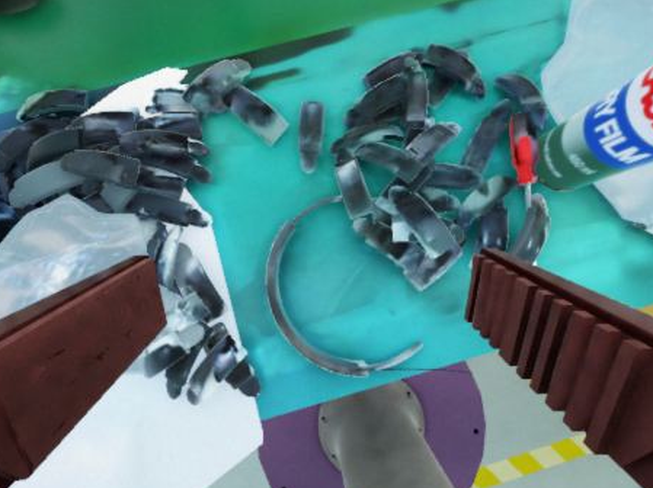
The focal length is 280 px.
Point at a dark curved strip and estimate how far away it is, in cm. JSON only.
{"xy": [114, 166], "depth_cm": 24.2}
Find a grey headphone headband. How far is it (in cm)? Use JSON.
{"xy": [285, 230], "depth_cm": 25.5}
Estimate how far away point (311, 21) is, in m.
0.304
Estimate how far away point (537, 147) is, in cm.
27.1
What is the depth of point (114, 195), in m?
0.262
